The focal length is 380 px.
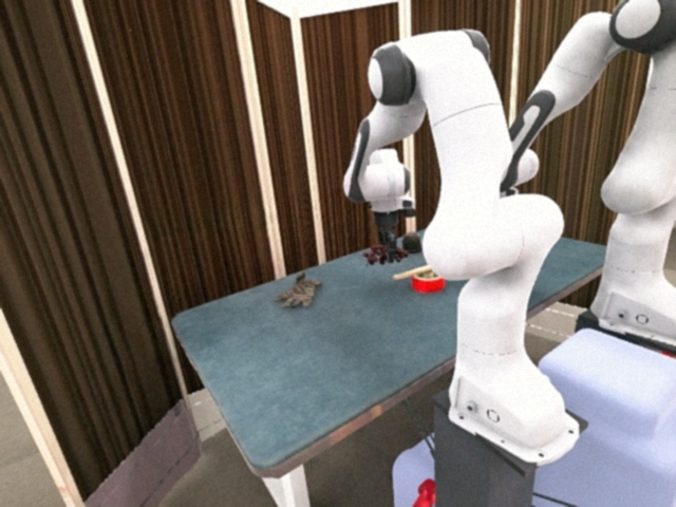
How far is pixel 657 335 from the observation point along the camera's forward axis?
85.9 cm

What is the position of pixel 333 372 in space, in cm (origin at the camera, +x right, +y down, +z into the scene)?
(-1.1, 26.9, 86.8)

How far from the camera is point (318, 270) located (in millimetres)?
1434

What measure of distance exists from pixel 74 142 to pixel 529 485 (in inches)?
53.65

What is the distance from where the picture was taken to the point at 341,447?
1.539 metres

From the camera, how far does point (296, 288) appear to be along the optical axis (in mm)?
1250

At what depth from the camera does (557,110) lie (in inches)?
34.67

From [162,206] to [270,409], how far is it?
2.872 ft

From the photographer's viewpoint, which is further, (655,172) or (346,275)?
(346,275)

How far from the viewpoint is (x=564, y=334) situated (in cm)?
195.7

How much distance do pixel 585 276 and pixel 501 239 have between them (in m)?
0.856

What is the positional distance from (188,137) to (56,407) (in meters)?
0.902

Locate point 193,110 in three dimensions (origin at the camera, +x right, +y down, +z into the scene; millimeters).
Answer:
(-499, -495, 1326)

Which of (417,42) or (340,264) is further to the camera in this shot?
(340,264)

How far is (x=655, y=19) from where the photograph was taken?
685mm

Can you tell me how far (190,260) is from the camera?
143.2 cm

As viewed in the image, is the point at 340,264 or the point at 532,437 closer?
the point at 532,437
